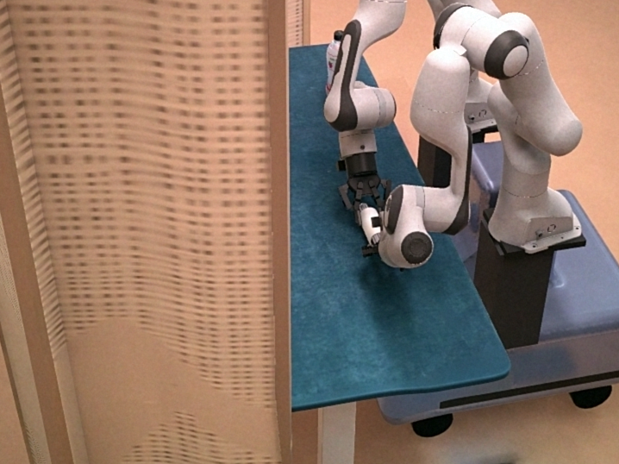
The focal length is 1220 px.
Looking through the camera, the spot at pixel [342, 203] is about 10.1 feet away.
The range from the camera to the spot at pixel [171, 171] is 6.9 feet.
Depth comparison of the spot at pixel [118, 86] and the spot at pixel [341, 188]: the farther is the spot at pixel [341, 188].
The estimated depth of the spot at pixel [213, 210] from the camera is 7.0 feet.
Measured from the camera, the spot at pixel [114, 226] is 7.2 feet away.
